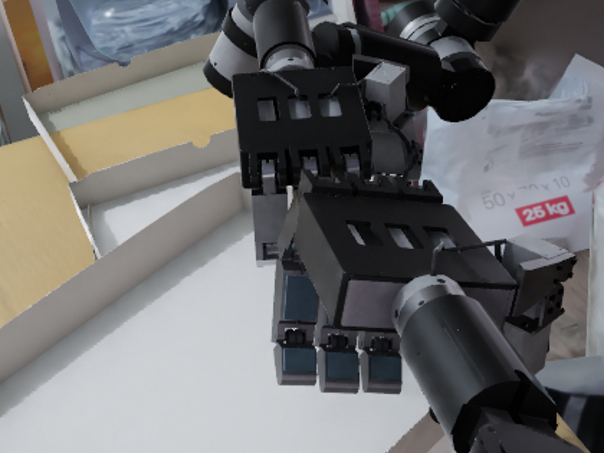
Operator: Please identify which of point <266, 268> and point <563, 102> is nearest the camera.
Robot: Point <266, 268>
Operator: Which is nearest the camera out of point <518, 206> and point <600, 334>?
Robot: Point <600, 334>
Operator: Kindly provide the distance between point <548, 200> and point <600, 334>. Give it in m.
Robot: 0.44 m
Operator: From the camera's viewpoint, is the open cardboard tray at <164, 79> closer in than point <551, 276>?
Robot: No
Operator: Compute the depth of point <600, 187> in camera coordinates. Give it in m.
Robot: 2.10 m
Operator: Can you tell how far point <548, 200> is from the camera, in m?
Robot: 2.54 m
